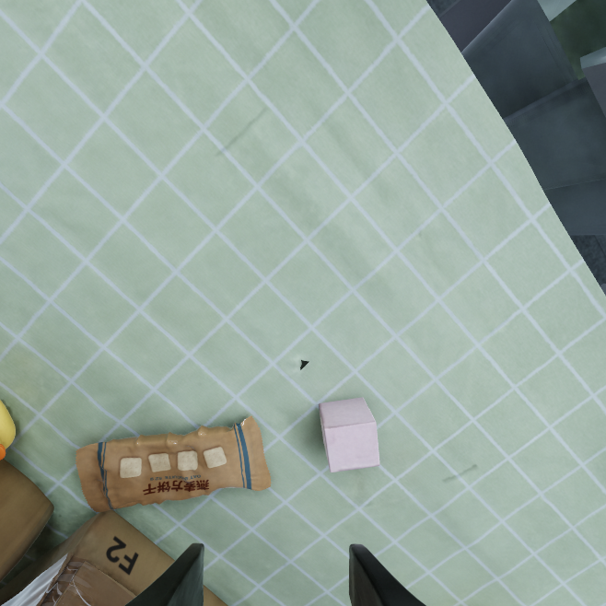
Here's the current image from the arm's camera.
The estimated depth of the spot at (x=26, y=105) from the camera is 7.3 in.
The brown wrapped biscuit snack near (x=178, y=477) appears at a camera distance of 8.9 in.
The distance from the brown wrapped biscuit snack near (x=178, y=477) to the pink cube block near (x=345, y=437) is 5.2 in.
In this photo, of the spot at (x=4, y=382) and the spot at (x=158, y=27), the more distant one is the spot at (x=4, y=382).
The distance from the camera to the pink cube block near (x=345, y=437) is 8.2 in.
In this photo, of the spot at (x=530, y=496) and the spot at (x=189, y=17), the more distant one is the spot at (x=530, y=496).
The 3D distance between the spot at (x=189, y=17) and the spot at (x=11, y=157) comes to 5.5 in.
